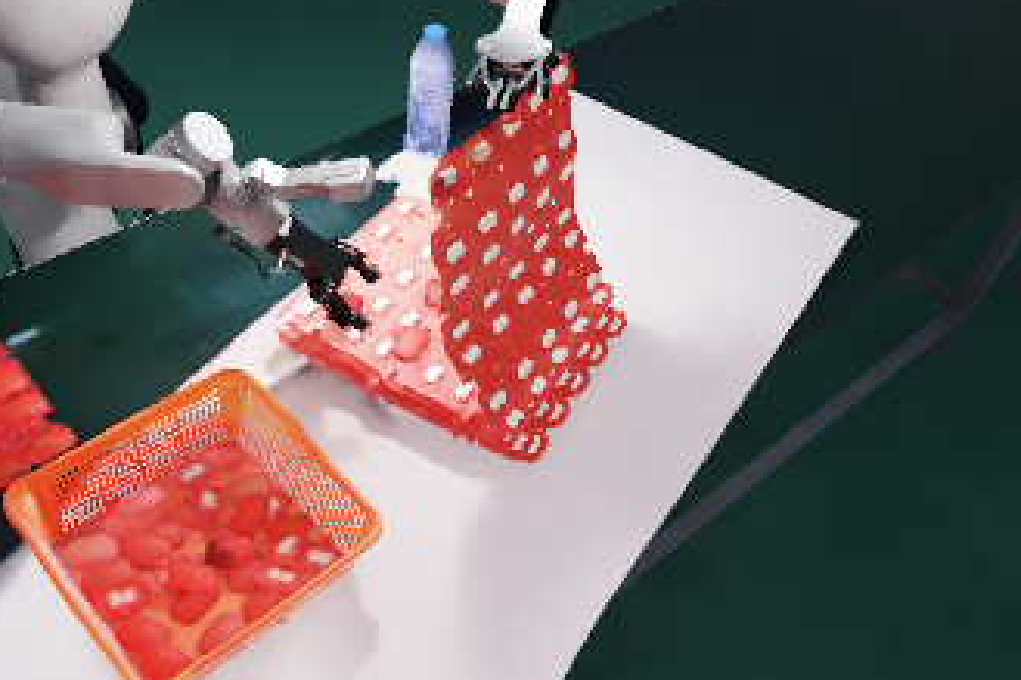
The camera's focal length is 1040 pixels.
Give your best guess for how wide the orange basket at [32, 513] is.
11.3 inches
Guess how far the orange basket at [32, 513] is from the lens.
41.4 inches
